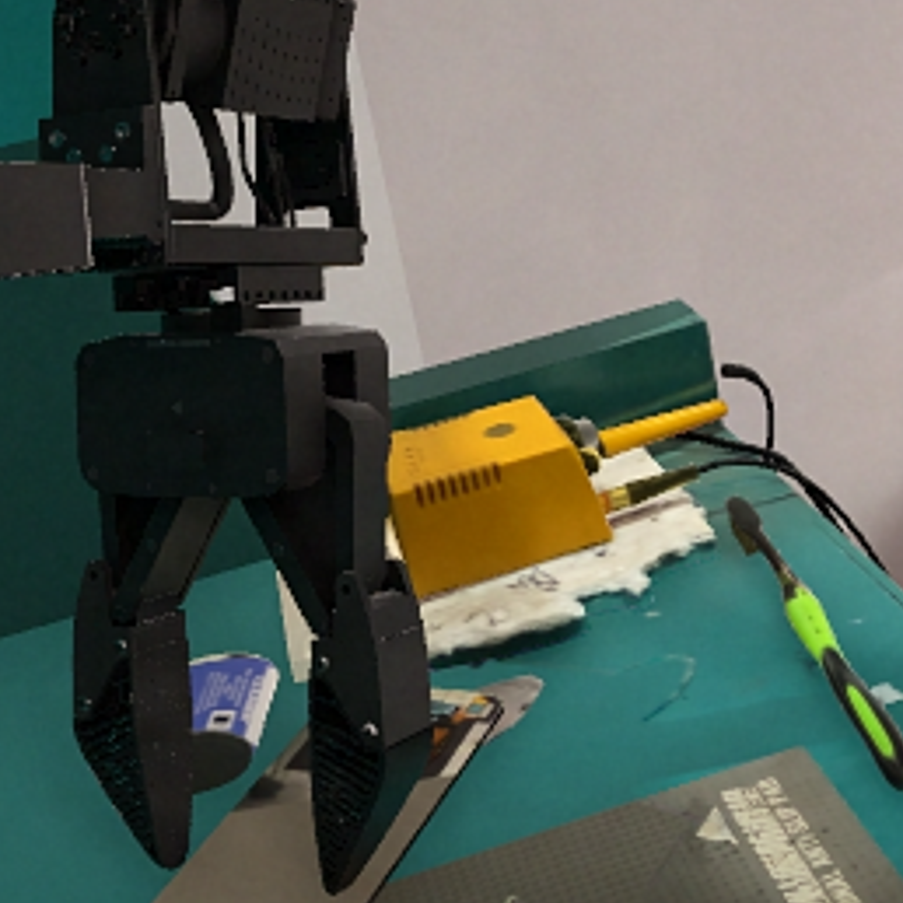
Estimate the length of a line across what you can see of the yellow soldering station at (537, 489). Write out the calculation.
True size ≈ 6.8 cm
Endpoints: (511, 403), (557, 555)
Apparent size = sqrt((557 - 511)^2 + (555 - 403)^2) = 159 px
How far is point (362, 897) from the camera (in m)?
0.491
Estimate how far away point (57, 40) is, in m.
0.472
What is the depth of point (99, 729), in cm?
51.7
